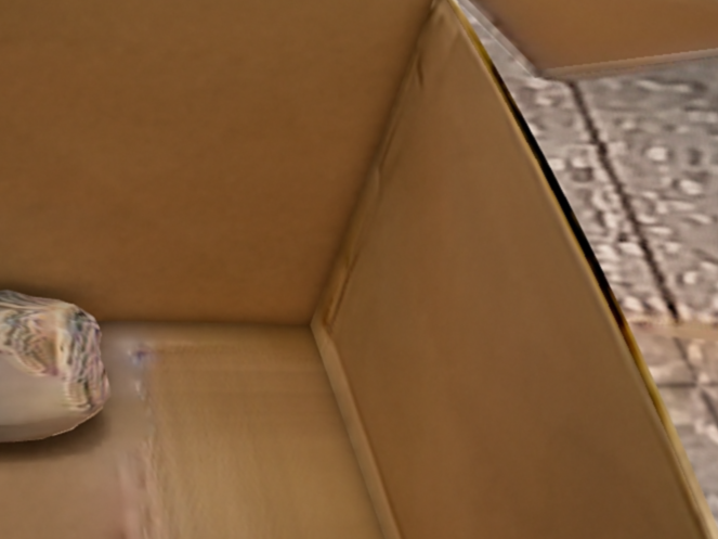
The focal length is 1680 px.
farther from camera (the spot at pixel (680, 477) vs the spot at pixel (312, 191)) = spot at pixel (312, 191)
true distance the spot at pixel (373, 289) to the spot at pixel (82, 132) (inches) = 8
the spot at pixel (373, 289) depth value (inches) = 42
